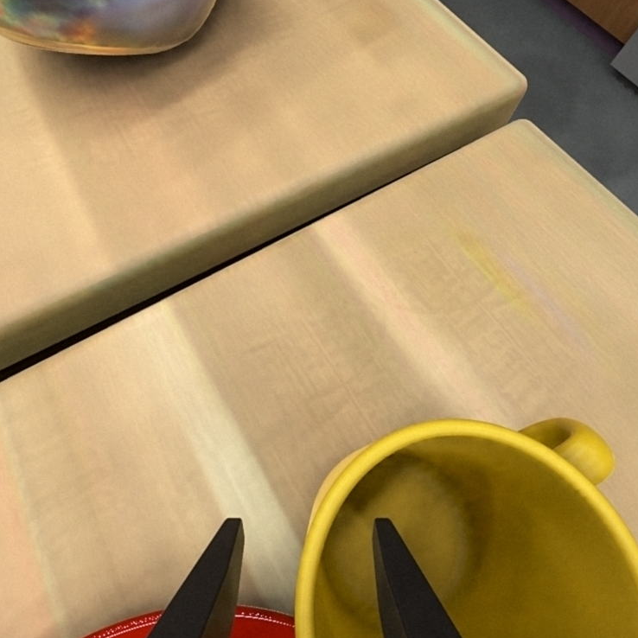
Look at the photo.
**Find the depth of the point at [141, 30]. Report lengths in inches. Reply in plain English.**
The distance from the camera to the point at [141, 30] is 9.8 in.

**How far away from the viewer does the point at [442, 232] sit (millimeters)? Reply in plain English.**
The point at [442, 232] has a depth from the camera of 240 mm.

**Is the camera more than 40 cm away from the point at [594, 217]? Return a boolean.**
False

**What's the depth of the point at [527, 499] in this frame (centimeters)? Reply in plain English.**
In this image, the depth of the point at [527, 499] is roughly 11.9 cm.

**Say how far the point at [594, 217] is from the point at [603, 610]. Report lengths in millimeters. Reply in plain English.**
The point at [594, 217] and the point at [603, 610] are 242 mm apart.

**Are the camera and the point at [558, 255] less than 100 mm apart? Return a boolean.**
False

